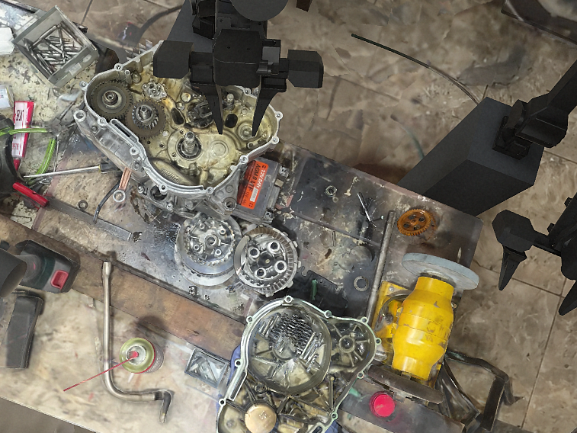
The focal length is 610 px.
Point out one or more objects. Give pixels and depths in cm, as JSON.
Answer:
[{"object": "orange gear", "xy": [415, 220], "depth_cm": 110.4}, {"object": "yellow bench grinder", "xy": [405, 342], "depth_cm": 95.9}, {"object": "steel rod", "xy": [376, 279], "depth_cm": 109.0}, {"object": "clutch basket", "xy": [274, 262], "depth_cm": 105.9}, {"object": "silver engine side cover", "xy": [260, 390], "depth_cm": 96.1}]

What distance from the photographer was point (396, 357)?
0.972 meters

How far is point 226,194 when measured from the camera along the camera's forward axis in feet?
3.033

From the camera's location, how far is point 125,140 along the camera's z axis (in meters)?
0.905

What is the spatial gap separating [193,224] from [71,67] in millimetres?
374

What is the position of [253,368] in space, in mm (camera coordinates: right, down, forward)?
(-57, 245, 979)

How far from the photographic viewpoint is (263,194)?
3.436ft

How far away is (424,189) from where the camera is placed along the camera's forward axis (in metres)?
1.438

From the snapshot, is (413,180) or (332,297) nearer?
(332,297)

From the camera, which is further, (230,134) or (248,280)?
(248,280)

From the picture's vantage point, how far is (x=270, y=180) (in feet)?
3.456

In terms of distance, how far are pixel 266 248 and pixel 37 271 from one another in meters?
0.374

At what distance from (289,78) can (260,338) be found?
488mm

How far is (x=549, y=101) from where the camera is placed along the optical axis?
100.4 centimetres

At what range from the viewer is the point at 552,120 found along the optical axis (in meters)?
1.016

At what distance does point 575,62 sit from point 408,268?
42.2 cm

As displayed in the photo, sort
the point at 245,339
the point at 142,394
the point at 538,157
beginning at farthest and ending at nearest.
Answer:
the point at 538,157, the point at 142,394, the point at 245,339

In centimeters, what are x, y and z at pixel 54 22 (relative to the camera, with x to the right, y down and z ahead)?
(-42.8, -35.5, 111.3)
